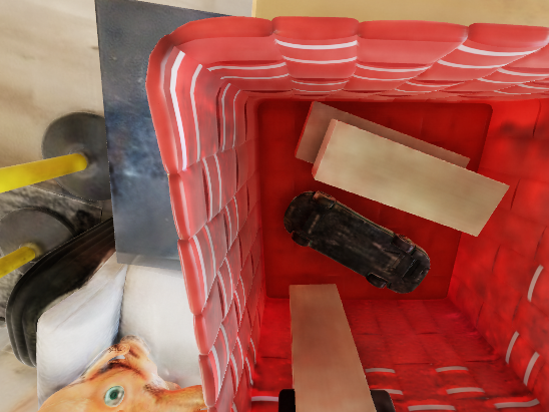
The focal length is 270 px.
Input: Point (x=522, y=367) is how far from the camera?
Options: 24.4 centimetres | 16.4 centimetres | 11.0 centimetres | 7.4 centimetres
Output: 11.0 centimetres
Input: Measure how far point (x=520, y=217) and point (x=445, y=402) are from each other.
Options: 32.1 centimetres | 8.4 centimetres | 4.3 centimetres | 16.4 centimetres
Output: 8.4 centimetres
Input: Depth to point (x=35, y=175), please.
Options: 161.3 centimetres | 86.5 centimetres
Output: 86.5 centimetres
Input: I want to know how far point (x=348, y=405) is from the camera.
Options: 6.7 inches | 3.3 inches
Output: 3.3 inches
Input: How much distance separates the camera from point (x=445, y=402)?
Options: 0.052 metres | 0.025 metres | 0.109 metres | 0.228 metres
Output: 0.109 metres
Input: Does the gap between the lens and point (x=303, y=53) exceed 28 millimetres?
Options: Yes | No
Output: Yes
